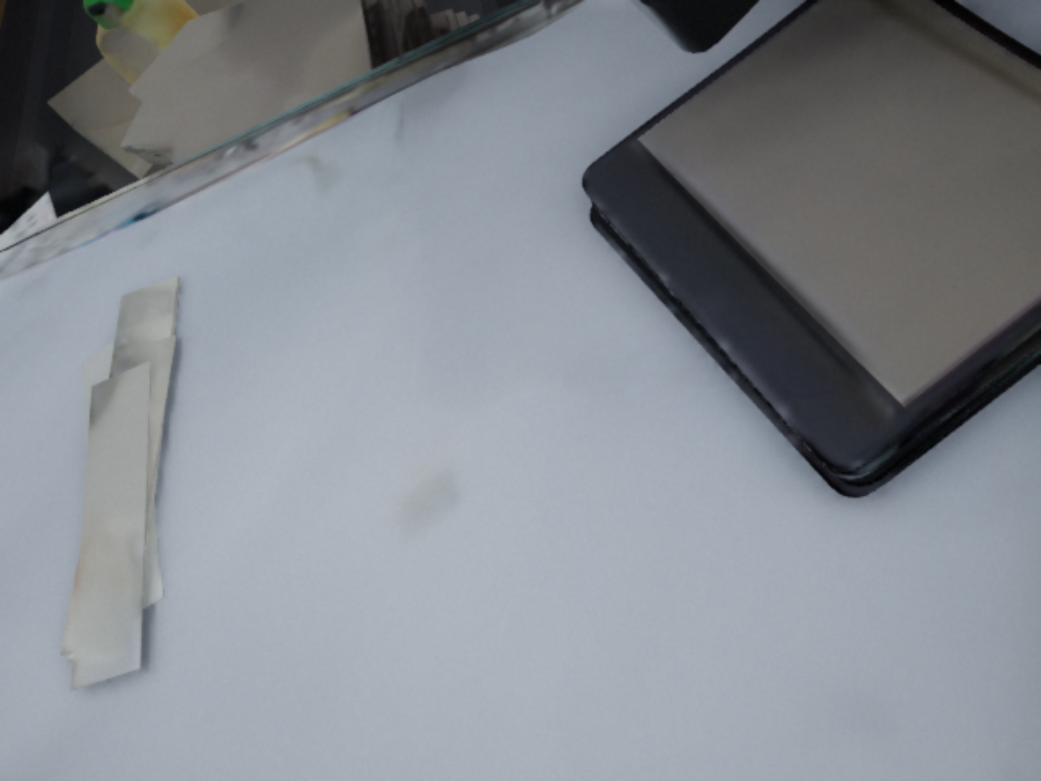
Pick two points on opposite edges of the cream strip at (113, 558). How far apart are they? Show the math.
True size ≈ 17.0 cm
Endpoints: (105, 680), (126, 371)
Apparent size = sqrt((126 - 105)^2 + (680 - 371)^2) = 310 px
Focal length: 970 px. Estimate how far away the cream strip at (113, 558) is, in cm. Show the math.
Distance = focal length * true size / apparent size = 970 * 17.0 / 310 = 53.2 cm
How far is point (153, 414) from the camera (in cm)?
52.5
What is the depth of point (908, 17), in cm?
39.8
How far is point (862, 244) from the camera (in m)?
0.363
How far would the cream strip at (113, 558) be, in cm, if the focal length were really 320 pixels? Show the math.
Distance = focal length * true size / apparent size = 320 * 17.0 / 310 = 17.5 cm
